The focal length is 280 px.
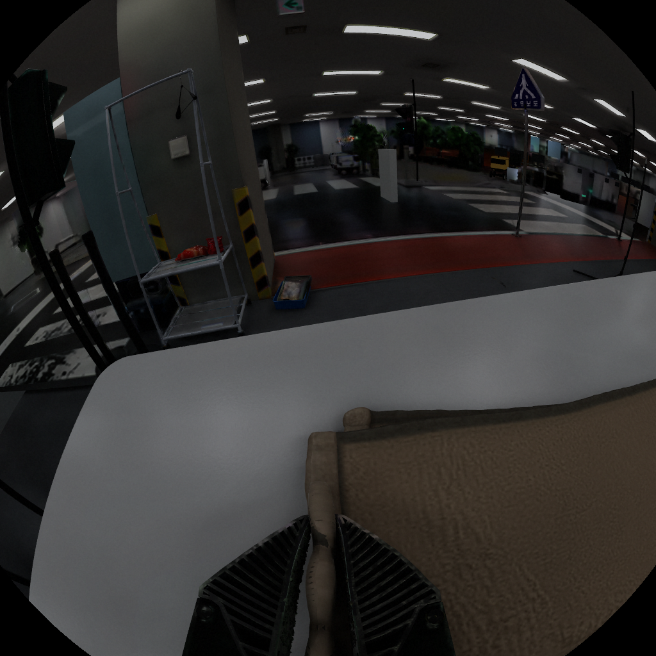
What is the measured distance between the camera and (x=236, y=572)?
6.5cm

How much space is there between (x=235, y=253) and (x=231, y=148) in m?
0.688

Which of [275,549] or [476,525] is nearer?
[275,549]

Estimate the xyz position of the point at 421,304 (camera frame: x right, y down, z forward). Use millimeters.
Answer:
(588, -147, 1688)

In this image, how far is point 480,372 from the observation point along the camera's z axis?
196 millimetres

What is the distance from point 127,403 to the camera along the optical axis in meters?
0.201

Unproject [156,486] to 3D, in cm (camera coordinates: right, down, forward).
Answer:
(-11.5, 10.7, 14.2)

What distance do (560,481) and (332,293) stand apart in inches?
72.55

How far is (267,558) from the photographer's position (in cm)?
7.4

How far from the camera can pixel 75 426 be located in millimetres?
178

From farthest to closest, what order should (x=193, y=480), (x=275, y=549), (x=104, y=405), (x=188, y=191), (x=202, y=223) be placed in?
1. (x=202, y=223)
2. (x=188, y=191)
3. (x=104, y=405)
4. (x=193, y=480)
5. (x=275, y=549)

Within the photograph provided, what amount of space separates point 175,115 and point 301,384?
182.0 centimetres

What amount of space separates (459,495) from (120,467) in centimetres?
22.8

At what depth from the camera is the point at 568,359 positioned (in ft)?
0.614

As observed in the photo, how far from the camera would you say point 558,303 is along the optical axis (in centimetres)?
25.4

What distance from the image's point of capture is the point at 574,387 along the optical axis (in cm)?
16.4

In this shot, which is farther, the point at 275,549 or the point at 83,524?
the point at 83,524
